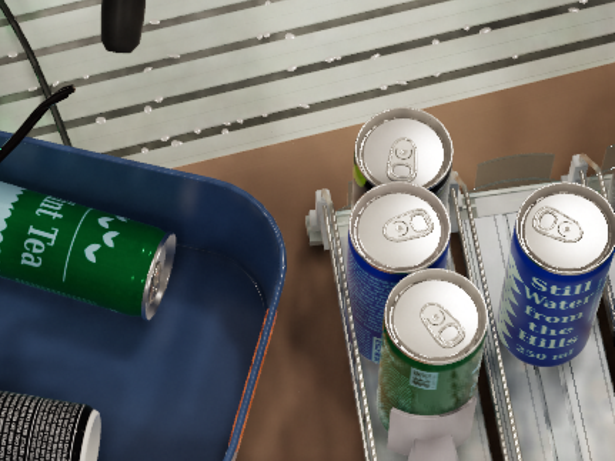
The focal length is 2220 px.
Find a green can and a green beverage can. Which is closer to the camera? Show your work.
Green can: at (24, 219), depth: about 125.0 cm
Green beverage can: at (450, 354), depth: about 111.6 cm
Comparison: 111.6 < 125.0
Closer to the camera: green beverage can
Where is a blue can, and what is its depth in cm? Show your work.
Position in the image: (552, 224)
Opposite edges: (506, 264), (604, 284)
Apparent span = sqrt((604 - 506)^2 + (284 - 264)^2) = 100 px
True span: about 5.2 cm
Distance from the camera = focal length * true span / apparent span = 2220 * 5.2 / 100 = 115.4 cm
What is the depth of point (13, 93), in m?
1.513
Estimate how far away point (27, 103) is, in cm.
150.8
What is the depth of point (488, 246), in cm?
128.3
